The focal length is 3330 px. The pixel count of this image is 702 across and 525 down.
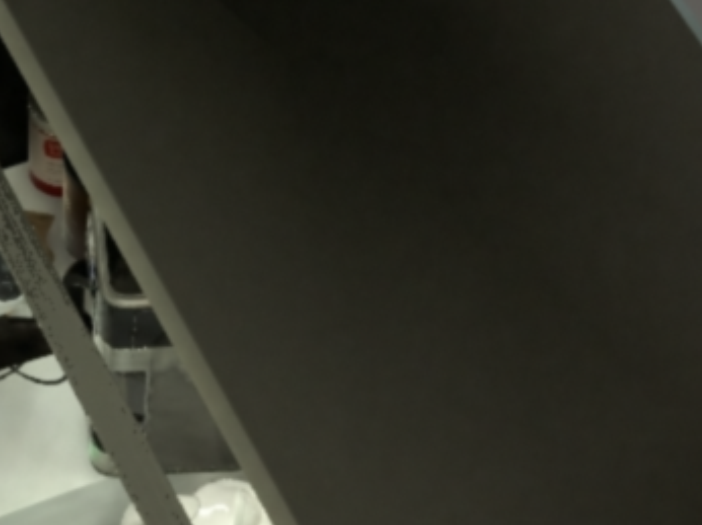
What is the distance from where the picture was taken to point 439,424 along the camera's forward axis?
1.904 metres

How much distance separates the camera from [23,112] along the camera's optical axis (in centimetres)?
422.0

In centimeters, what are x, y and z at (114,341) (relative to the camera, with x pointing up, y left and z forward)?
(-8.9, 26.7, 376.5)

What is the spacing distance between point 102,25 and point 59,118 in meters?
0.069

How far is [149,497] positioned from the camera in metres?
1.878

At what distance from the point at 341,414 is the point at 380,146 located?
19.9 centimetres

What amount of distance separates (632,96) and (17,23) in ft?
1.256

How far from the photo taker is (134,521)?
3.873 meters

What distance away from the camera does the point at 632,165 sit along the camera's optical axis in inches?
79.91

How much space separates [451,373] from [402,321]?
46 millimetres

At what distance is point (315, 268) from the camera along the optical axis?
1.964m

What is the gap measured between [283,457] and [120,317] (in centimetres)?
185.6

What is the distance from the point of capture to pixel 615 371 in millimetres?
1936

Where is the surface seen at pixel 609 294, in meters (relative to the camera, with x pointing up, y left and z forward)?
(-0.019, -0.153, 1.969)

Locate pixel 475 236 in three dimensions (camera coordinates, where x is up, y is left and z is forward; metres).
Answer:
(0.016, -0.074, 1.988)

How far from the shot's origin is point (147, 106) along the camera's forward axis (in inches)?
79.85

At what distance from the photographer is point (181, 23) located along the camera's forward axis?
207.0 centimetres
